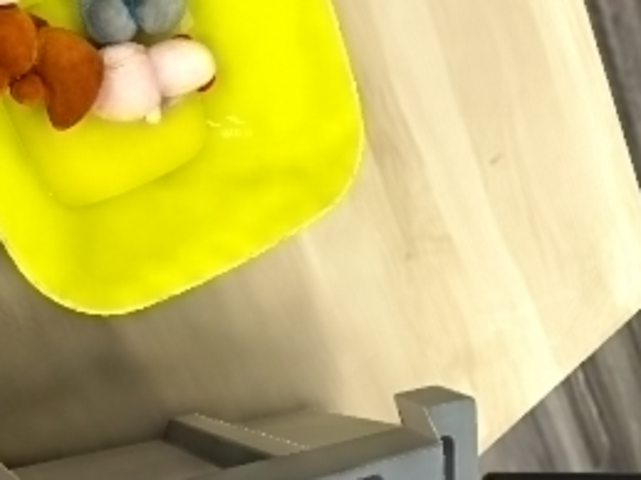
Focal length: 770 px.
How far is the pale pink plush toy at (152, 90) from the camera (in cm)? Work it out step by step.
Real span ≈ 3.9 cm
Endpoints: (152, 44), (152, 123)
Span in pixels = 123 − 44 = 79 px
Distance from the camera = focal length × real span ÷ span in pixels = 770 × 3.9 ÷ 79 = 38.0 cm
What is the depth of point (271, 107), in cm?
42.6
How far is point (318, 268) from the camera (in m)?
0.494
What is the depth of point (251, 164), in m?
0.431
